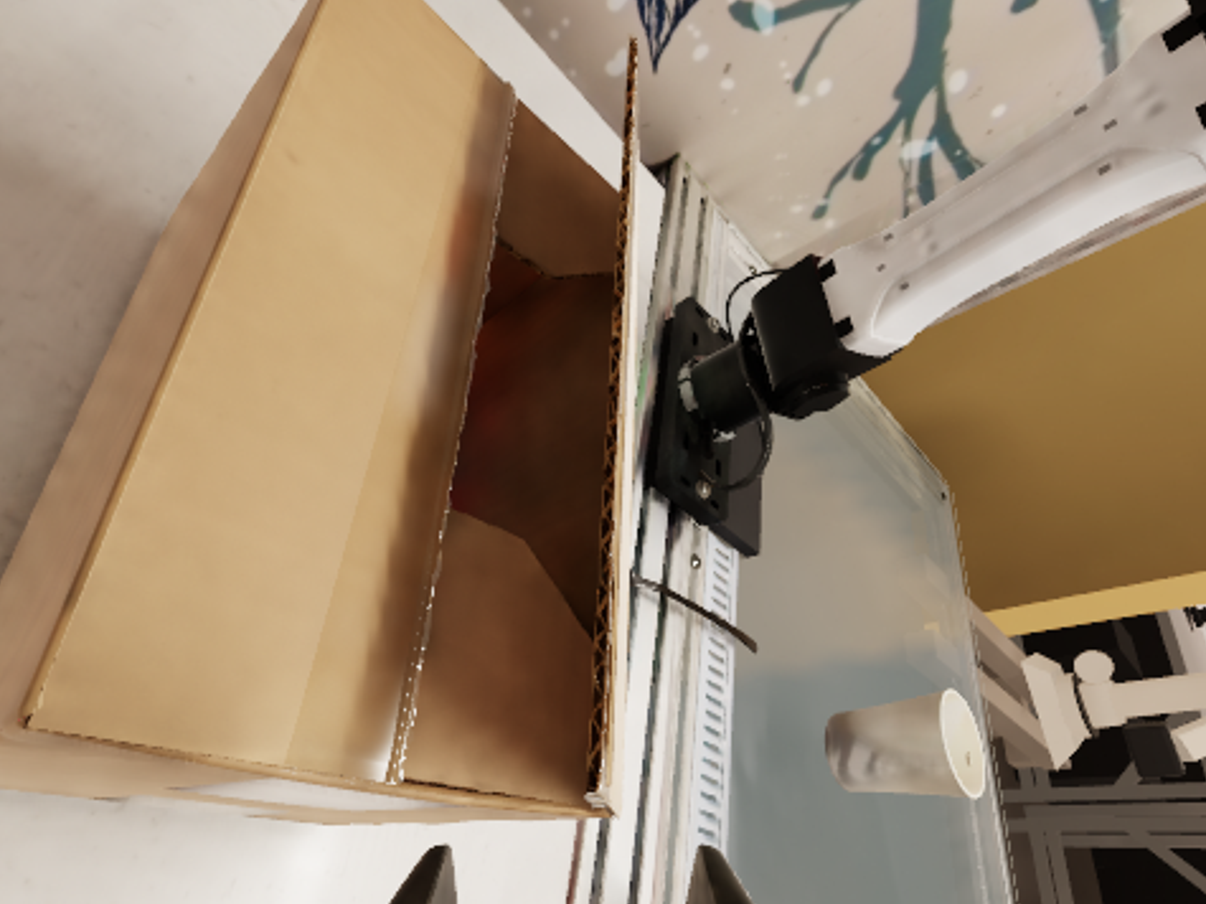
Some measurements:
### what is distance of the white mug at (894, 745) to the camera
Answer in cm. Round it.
About 54 centimetres from the camera.

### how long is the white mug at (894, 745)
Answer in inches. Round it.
5 inches.

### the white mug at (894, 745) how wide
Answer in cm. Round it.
Close to 7 centimetres.

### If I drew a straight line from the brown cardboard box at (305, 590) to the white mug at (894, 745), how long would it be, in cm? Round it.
It comes to 52 centimetres.

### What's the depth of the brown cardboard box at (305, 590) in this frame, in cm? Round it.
Looks like 14 centimetres.

